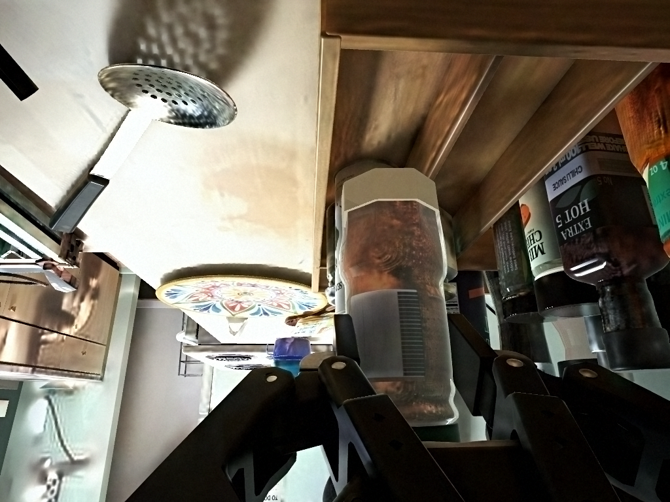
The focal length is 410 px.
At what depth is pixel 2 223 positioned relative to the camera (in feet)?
1.549

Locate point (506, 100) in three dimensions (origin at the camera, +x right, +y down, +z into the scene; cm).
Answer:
(9.9, -8.7, 23.8)

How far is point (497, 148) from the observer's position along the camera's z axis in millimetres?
284

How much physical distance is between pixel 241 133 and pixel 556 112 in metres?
0.193

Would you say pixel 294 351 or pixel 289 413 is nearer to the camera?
pixel 289 413

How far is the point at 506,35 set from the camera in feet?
0.490

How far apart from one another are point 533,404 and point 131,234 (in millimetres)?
446

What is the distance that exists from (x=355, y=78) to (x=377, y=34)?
0.078 m

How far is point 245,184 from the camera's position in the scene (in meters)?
0.348

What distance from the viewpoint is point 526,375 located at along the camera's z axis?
116mm

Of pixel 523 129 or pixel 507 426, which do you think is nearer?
pixel 507 426

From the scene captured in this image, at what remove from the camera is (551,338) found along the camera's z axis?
0.502 metres

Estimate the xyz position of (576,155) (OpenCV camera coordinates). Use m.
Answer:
(0.135, -0.053, 0.232)

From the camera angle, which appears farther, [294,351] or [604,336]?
[294,351]

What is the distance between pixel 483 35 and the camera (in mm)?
149

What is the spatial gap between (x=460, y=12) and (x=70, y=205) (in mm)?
341

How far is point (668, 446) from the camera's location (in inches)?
3.80
